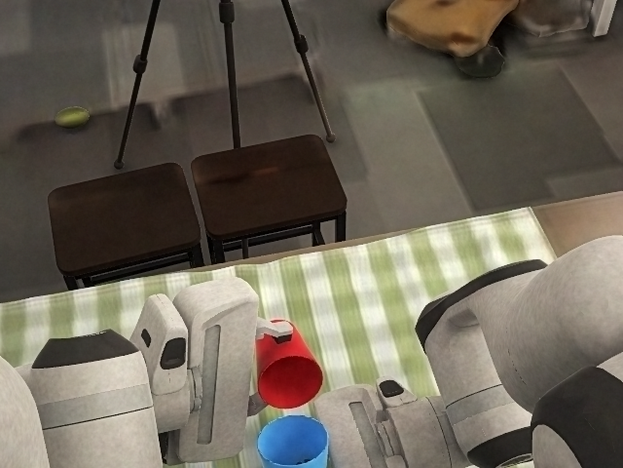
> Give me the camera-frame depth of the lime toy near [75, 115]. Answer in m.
2.57 m
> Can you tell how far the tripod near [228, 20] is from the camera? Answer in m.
1.78 m
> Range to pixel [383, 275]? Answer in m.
1.21 m
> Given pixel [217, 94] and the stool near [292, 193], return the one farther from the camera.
Pixel [217, 94]
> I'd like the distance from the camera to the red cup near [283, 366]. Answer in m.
0.88 m
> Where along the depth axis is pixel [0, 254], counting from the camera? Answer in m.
2.25 m
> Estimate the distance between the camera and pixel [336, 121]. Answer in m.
2.59 m
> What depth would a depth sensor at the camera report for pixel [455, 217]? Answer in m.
2.31 m
